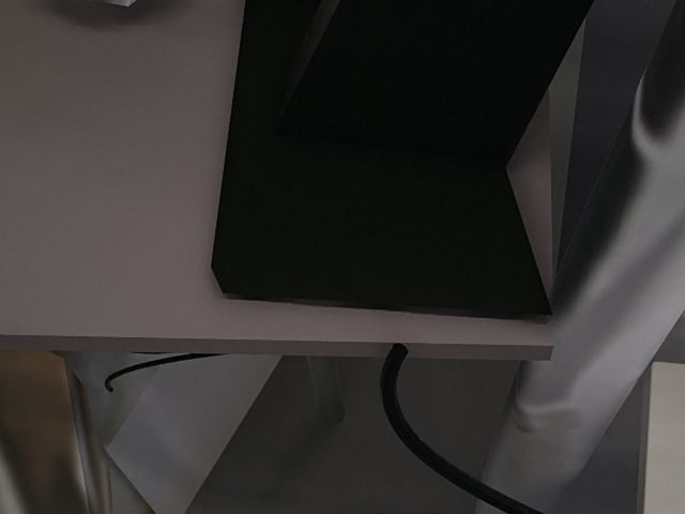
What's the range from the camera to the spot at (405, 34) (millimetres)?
537
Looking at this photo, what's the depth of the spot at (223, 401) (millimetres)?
1291
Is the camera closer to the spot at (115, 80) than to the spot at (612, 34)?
yes
